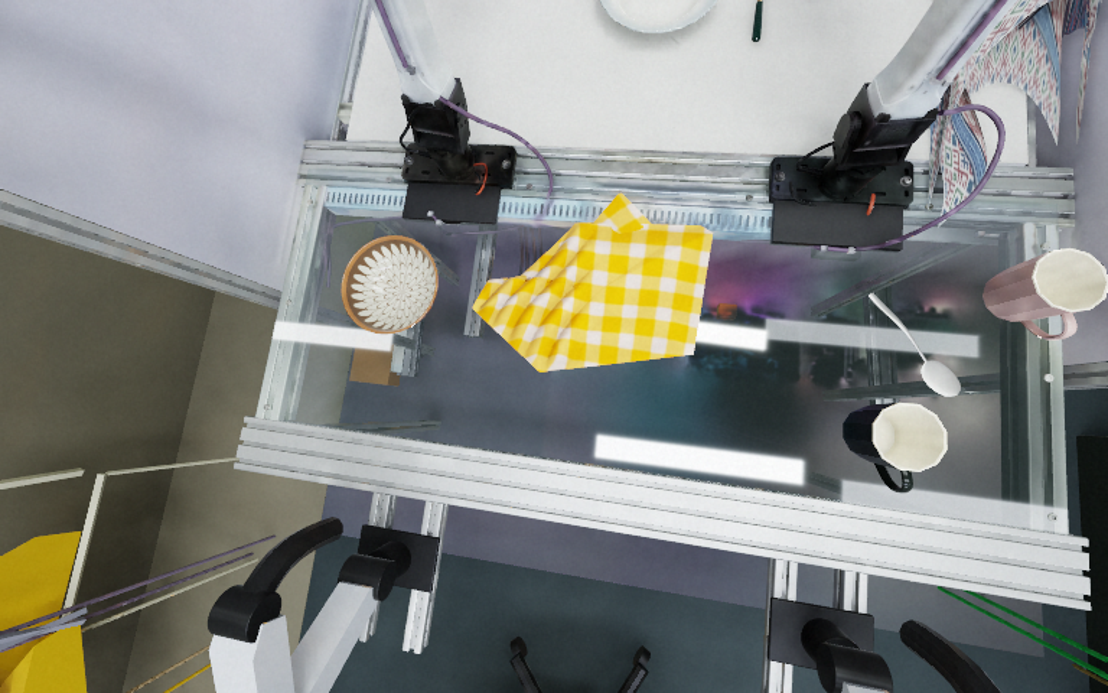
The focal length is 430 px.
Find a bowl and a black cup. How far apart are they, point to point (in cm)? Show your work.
Bowl: at (378, 302), depth ~ 72.9 cm
Black cup: at (886, 441), depth ~ 60.6 cm
Difference in the image plane ~ 78.7 cm
Depth difference = 72.9 - 60.6 = 12.3 cm
Total distance = sqrt(difference in the image plane**2 + depth difference**2) = sqrt(78.7**2 + 12.3**2) = 79.7 cm
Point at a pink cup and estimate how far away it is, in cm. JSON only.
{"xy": [1062, 277], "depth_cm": 57.3}
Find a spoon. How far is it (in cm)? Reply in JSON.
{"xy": [945, 381], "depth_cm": 60.8}
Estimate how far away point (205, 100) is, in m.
0.630
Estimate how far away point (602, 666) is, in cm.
129.7
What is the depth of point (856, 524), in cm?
60.4
